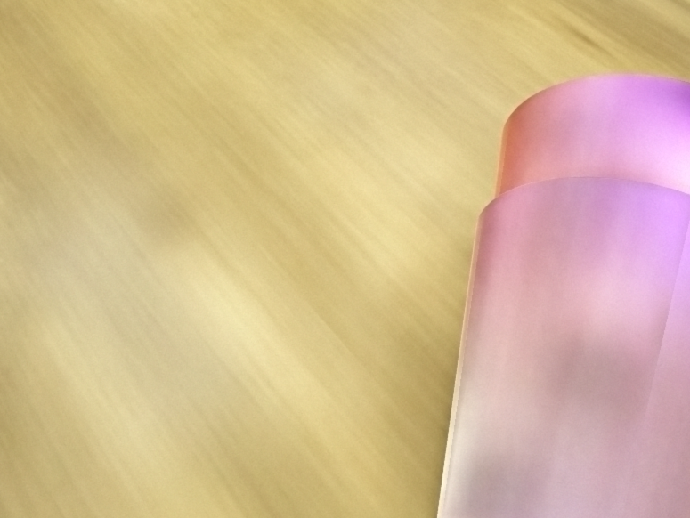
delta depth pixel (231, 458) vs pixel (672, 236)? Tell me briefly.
0.062 metres, approximately.
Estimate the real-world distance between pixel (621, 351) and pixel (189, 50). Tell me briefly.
Close to 0.241 metres.
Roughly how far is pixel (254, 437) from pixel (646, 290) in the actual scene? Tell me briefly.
About 0.126 metres, straight-line.
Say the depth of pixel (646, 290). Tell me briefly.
Maybe 0.197 metres.
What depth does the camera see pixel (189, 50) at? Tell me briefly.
Depth: 0.368 metres.
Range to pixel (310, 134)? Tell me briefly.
Somewhere near 0.332 metres.
